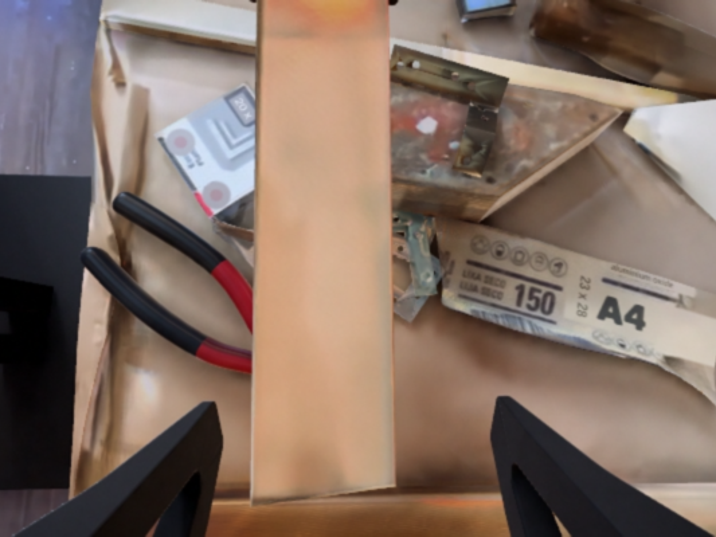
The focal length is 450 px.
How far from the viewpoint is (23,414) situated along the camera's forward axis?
2.838ft

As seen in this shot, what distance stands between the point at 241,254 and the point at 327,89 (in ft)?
0.432

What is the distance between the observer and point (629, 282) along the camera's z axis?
25.8 centimetres

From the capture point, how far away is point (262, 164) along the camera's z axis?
5.75 inches

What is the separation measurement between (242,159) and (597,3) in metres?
0.239

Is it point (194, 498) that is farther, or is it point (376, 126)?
point (376, 126)

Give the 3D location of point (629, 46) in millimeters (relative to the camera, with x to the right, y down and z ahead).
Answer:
(166, -136, 265)

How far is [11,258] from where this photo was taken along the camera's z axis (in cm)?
91.3

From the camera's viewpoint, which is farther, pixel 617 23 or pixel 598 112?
pixel 617 23

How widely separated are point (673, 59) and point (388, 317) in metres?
0.263

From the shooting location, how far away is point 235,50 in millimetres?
279

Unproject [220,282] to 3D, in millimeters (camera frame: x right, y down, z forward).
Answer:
(-73, 8, 241)

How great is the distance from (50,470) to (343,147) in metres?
0.990

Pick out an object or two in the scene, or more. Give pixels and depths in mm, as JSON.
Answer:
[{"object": "bent metal bracket", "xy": [431, 69], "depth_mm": 234}, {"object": "thick wood batten", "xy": [302, 214], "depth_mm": 143}, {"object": "printed beige paper strip", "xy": [579, 313], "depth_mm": 254}, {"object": "brown wooden handle", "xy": [705, 74], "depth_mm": 263}]

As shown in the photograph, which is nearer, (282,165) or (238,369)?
(282,165)

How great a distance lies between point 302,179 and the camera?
14.5cm

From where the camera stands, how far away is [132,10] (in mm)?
275

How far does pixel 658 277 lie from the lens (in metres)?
0.259
